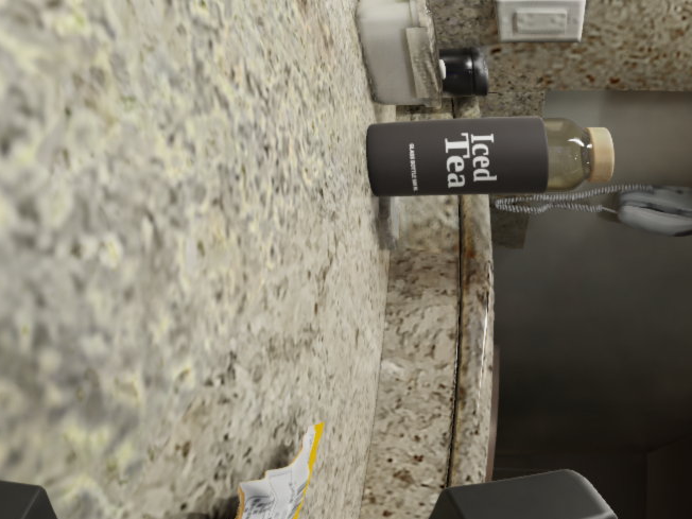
The food container at (382, 29) has a depth from the camera of 43.2 cm.
The camera sees the bottle at (461, 154) at a depth of 42.4 cm.
The spot at pixel (486, 304) is at a depth of 51.1 cm.
Relative to the camera, the spot at pixel (397, 53) sits at a depth of 45.0 cm.
The spot at pixel (356, 91) appears at a camera distance of 41.5 cm.
Between the spot at pixel (53, 400) and the spot at pixel (605, 353), the one more in the foreground is the spot at pixel (53, 400).
The distance between the lens and the spot at pixel (433, 456) is 45.5 cm.
From the lens, the spot at pixel (26, 65) is about 8.4 cm away.
